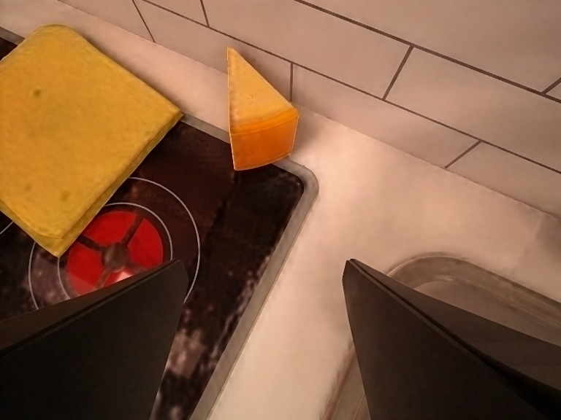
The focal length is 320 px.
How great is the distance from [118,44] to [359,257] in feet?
0.666

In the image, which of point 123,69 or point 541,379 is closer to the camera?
point 541,379

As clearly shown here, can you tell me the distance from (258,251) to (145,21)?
0.154m

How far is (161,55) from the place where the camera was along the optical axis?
208 millimetres

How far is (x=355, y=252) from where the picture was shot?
0.582 feet

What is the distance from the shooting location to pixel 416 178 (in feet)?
0.617

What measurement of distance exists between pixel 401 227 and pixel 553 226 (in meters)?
0.086

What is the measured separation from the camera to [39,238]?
0.171 m

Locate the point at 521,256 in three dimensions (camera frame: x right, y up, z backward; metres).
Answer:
(0.133, -0.026, -0.177)

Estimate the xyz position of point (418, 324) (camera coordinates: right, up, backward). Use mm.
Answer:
(22, -18, -52)

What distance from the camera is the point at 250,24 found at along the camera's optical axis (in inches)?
6.08

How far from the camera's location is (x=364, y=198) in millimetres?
185

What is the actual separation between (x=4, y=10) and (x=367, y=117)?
0.251 metres

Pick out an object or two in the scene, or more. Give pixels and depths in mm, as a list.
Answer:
- yellow square slab [101, 116]: 184 mm
- cheese wedge [253, 103]: 156 mm

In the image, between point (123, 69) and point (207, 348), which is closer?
point (207, 348)

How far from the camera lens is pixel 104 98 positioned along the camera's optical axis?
18.7 centimetres

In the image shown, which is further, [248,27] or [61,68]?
[61,68]

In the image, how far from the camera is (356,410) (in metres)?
0.155
